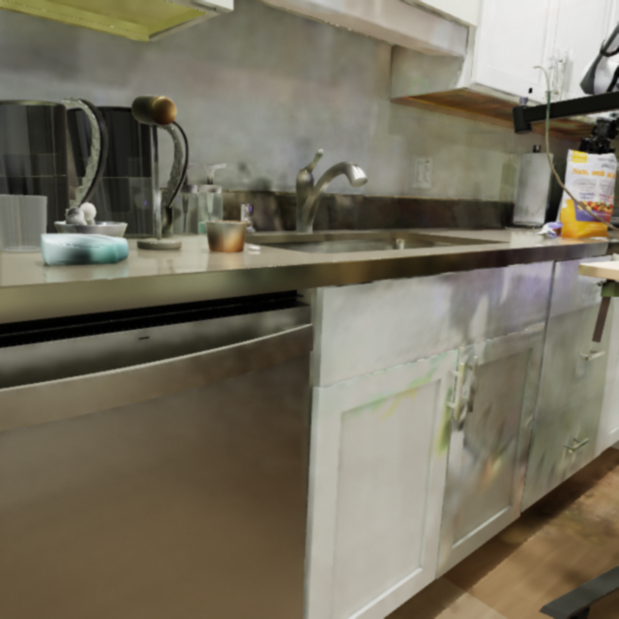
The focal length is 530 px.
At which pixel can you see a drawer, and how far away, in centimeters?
(585, 427), 180.1 centimeters

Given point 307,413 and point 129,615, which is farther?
point 307,413

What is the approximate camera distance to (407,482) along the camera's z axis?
1145 millimetres

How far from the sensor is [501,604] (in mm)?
1378

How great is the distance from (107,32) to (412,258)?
0.821 meters

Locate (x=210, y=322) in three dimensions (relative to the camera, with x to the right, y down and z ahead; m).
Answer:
(-0.138, 0.018, 0.742)

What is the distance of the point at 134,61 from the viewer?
3.964ft

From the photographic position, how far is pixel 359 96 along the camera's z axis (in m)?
1.686

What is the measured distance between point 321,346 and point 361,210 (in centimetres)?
96.2

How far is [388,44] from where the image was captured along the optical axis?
1715 millimetres

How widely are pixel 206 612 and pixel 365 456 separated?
0.383 meters

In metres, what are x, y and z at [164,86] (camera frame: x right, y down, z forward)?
(-0.344, -0.530, 1.265)

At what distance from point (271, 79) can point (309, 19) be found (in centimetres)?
22.2

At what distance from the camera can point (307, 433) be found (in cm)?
91.1

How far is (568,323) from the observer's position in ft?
5.073

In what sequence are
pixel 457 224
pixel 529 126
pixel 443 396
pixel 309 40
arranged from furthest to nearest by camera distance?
pixel 457 224 > pixel 309 40 > pixel 443 396 > pixel 529 126

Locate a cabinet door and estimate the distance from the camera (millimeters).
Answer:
(500, 410), 1375 millimeters

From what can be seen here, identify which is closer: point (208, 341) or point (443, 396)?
point (208, 341)

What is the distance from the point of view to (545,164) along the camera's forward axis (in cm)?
218.3
